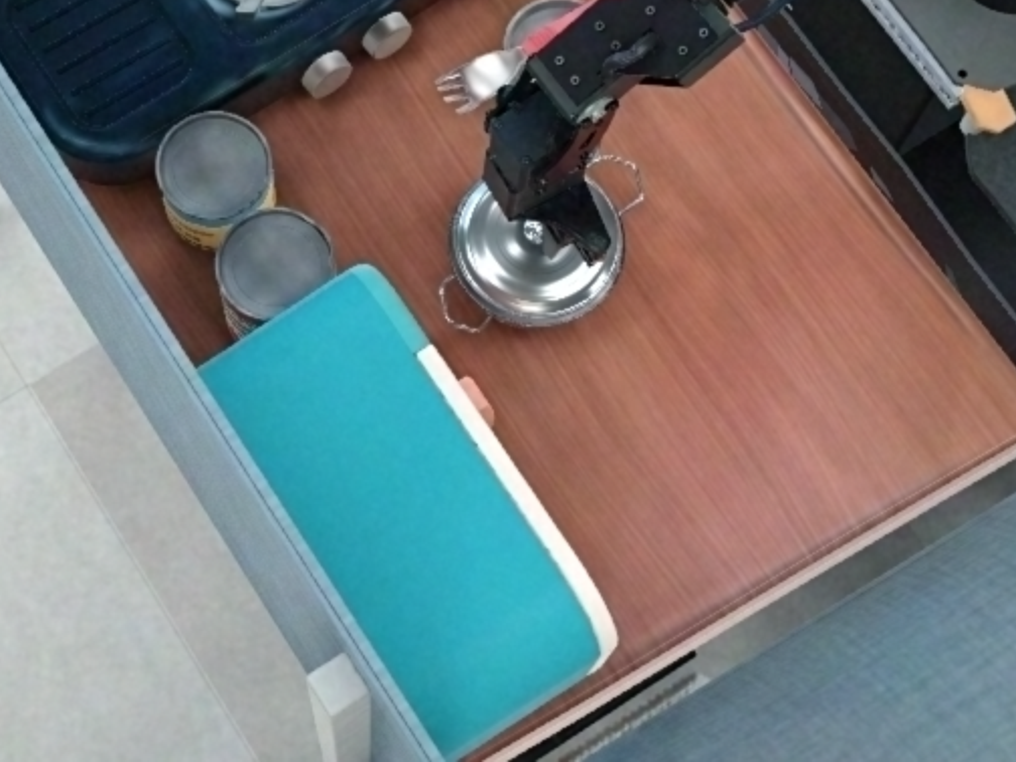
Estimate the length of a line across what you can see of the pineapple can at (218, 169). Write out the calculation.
Physical span ≈ 6.9 cm
Edges: (166, 211), (263, 135)
Apparent span = √((263 - 166)² + (211 - 135)²) = 123 px
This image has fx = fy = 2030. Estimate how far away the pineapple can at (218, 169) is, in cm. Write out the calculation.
Distance = focal length × physical span / apparent span = 2030 × 6.9 / 123 = 113.9 cm
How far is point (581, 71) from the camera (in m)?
0.924
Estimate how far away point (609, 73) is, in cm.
91.7
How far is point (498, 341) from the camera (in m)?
1.157
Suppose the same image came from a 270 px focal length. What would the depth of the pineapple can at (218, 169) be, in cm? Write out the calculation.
Distance = focal length × physical span / apparent span = 270 × 6.9 / 123 = 15.1 cm
